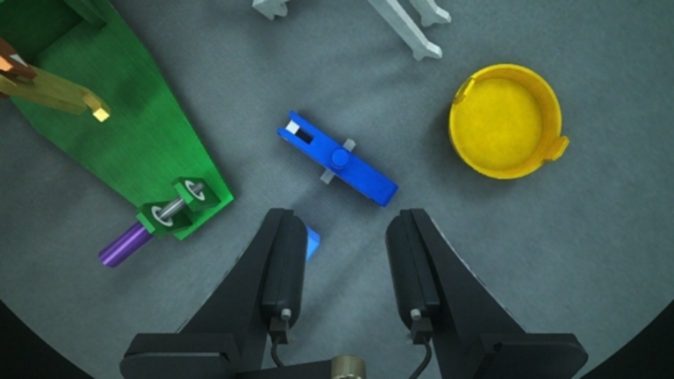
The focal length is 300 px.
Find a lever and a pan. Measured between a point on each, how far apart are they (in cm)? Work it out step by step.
Lever: at (323, 154), depth ≈ 23.2 cm
Pan: at (504, 119), depth ≈ 24.5 cm
Gap in the image plane ≈ 14.8 cm
Depth gap = 24.5 - 23.2 = 1.3 cm
Distance = √(gap in the image plane² + depth gap²) = √(14.8² + 1.3²) = 14.9 cm
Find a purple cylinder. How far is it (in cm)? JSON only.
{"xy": [113, 254], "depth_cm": 19.6}
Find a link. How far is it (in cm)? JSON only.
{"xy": [52, 93], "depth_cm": 16.5}
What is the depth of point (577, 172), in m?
0.261
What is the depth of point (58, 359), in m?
0.012
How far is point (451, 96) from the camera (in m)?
0.256
